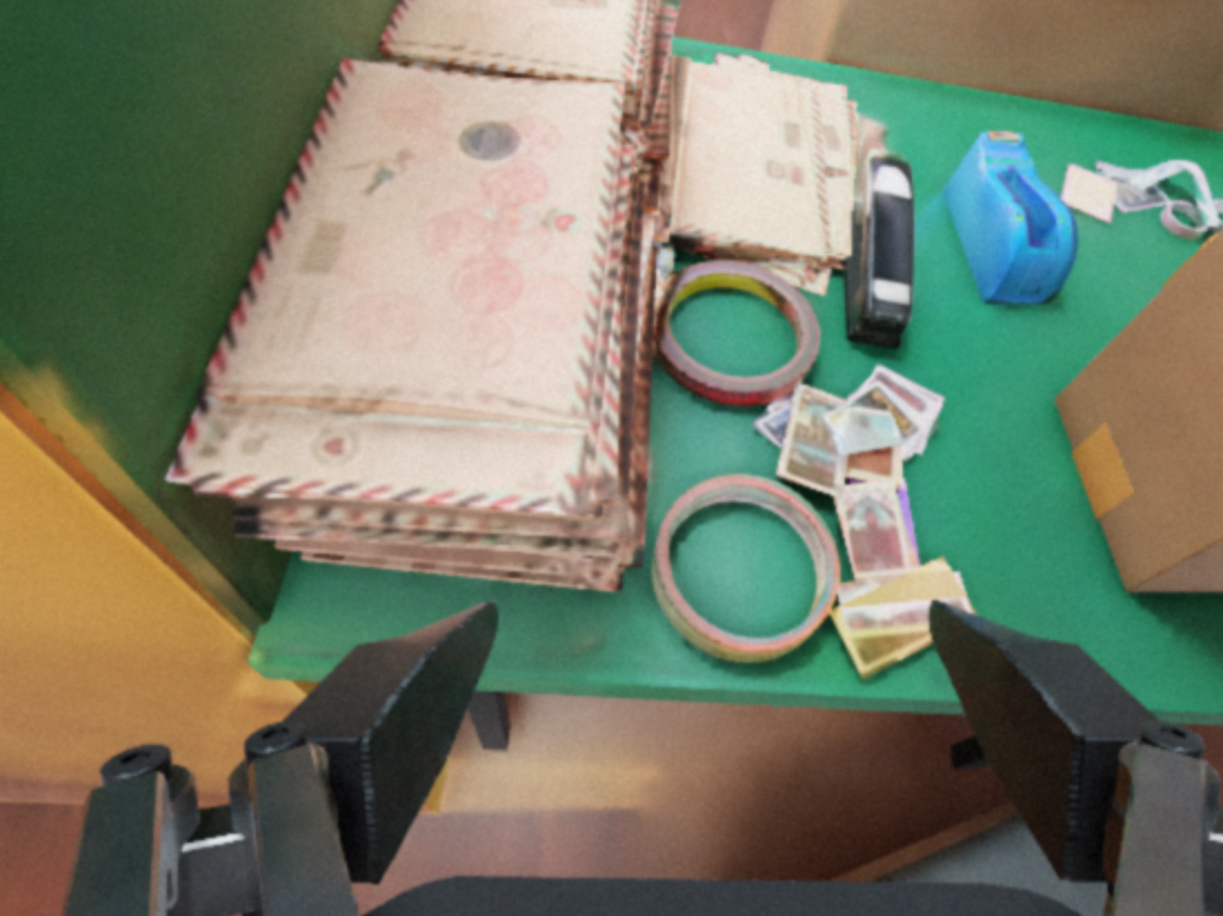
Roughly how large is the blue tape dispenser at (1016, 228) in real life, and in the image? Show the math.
Real size: about 12.1 cm
Edges: (983, 133), (1044, 304)
Size in pixels = sqrt((1044 - 983)^2 + (304 - 133)^2) = 182 px
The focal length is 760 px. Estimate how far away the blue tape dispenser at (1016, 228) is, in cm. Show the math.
Distance = focal length * real size / size in pixels = 760 * 12.1 / 182 = 50.5 cm
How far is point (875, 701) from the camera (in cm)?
35.0
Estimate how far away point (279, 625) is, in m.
0.318
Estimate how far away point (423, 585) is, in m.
0.337
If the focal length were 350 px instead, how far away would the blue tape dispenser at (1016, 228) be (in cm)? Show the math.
Distance = focal length * real size / size in pixels = 350 * 12.1 / 182 = 23.3 cm
